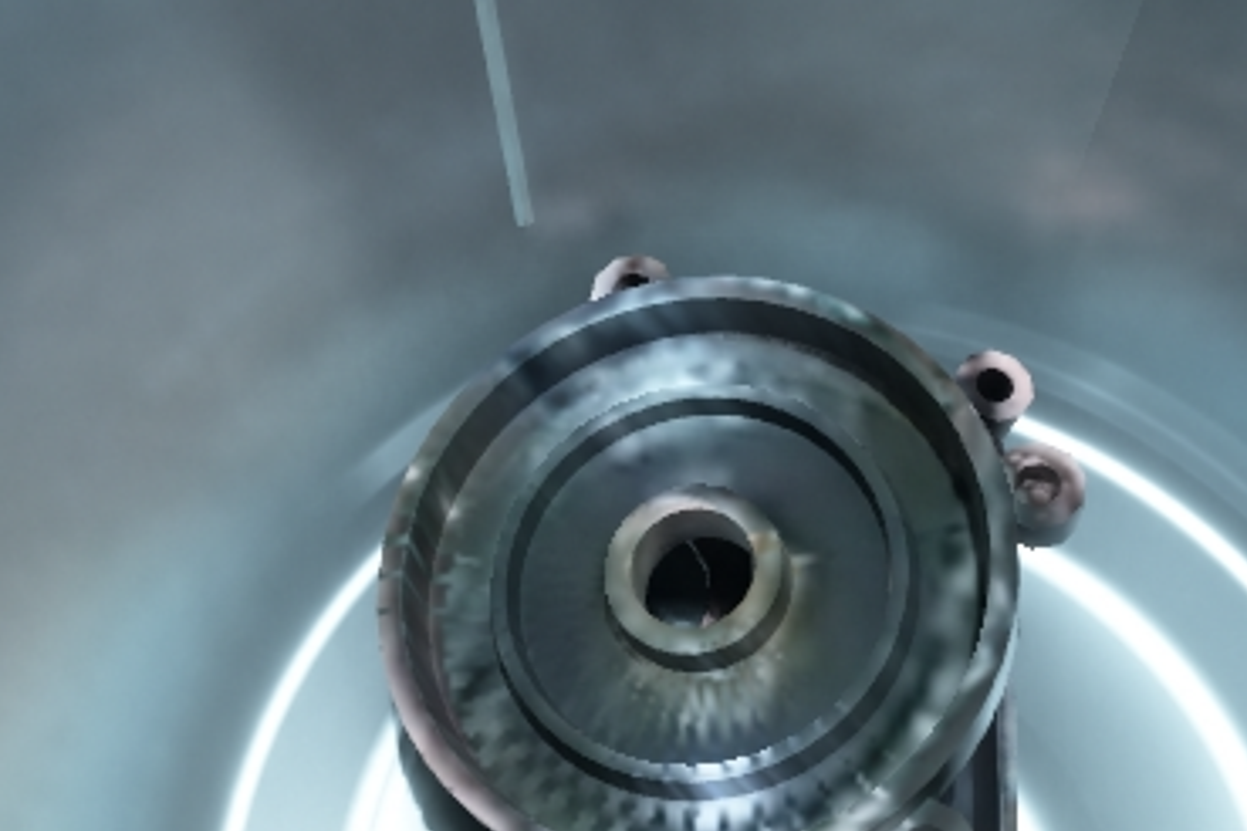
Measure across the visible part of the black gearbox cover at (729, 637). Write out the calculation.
Physical size ~ 5.7 cm
Opposite edges: (385, 538), (992, 713)
Size in pixels = sqrt((992 - 385)**2 + (713 - 538)**2) = 632 px
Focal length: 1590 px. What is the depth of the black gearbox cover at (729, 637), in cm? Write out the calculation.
Depth = focal length * physical size / size in pixels = 1590 * 5.7 / 632 = 14.3 cm
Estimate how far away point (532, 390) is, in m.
0.16
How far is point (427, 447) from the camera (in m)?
0.15
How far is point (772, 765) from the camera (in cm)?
13.6
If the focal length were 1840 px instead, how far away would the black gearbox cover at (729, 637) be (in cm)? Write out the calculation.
Depth = focal length * physical size / size in pixels = 1840 * 5.7 / 632 = 16.6 cm
